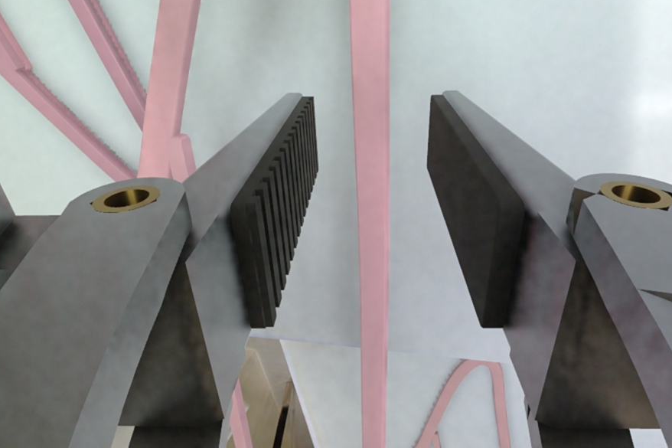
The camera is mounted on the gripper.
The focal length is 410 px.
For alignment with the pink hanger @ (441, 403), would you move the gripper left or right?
Right.
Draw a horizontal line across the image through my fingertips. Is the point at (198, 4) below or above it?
Above.
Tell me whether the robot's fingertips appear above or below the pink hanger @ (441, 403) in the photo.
Above.
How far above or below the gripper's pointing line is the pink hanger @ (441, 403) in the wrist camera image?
Down: 30.2 cm.
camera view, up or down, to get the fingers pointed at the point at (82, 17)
Up.
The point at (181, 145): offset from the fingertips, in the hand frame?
Left: 6.0 cm, then down: 0.9 cm, then forward: 1.7 cm.
